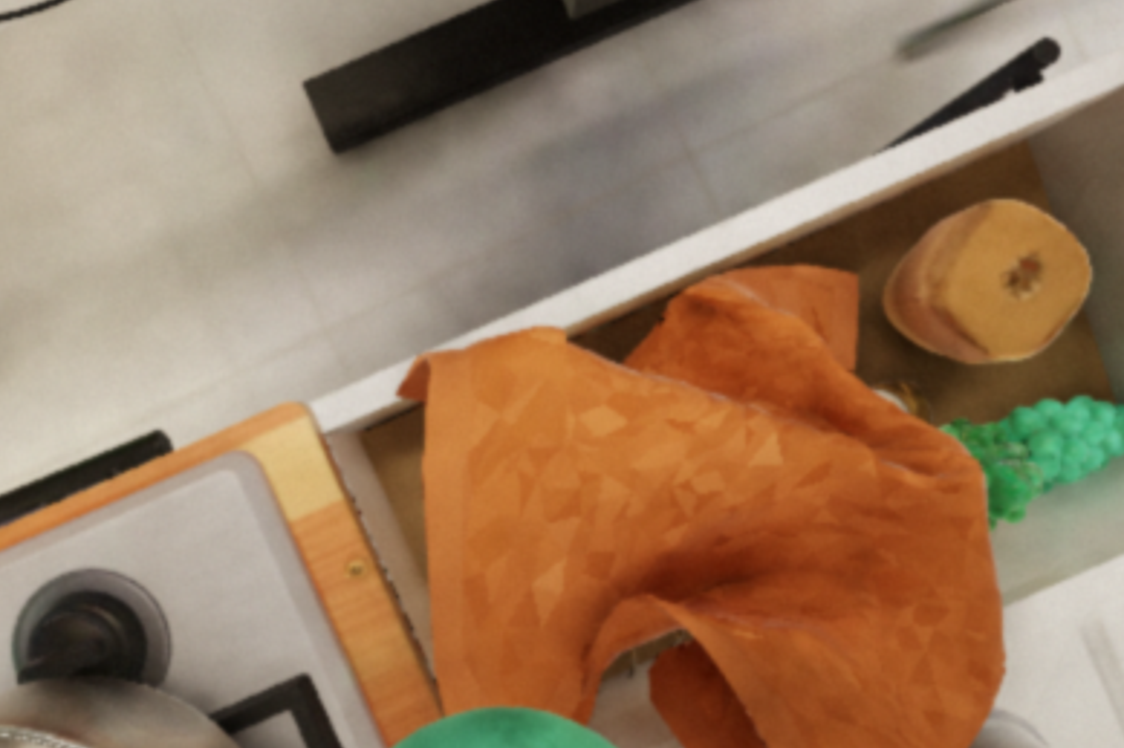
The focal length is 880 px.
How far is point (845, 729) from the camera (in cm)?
25.0
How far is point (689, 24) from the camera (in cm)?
86.7
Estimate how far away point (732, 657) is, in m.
0.25
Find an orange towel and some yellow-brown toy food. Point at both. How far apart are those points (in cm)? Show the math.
Orange towel: pixel (813, 697), depth ≈ 24.6 cm
Yellow-brown toy food: pixel (975, 293), depth ≈ 33.3 cm
Offset across the image ≈ 15.6 cm
Depth offset = 33.3 − 24.6 = 8.7 cm
Straight-line distance = √(offset across the image² + depth offset²) = √(15.6² + 8.7²) = 17.9 cm
